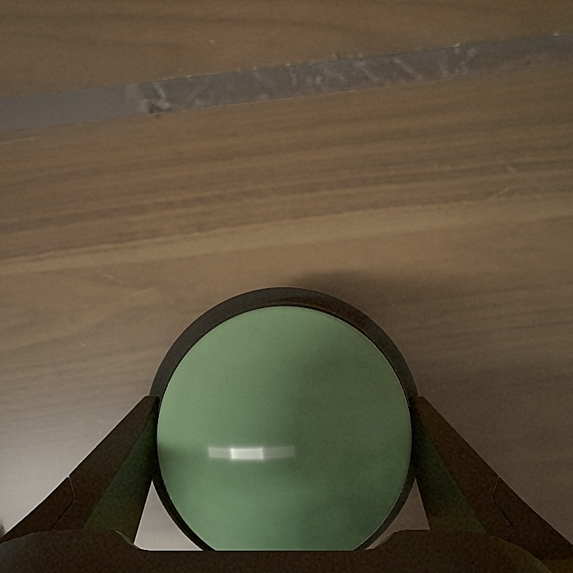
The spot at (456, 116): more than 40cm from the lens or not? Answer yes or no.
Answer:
no
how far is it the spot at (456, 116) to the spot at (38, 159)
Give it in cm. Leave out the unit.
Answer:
20.7
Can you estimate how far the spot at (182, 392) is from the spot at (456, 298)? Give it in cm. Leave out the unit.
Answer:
14.5
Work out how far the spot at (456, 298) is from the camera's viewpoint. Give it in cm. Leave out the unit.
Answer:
22.3
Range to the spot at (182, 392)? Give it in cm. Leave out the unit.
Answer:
12.8
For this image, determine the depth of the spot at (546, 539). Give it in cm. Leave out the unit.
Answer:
9.6
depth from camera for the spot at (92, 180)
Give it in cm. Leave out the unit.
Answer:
23.1
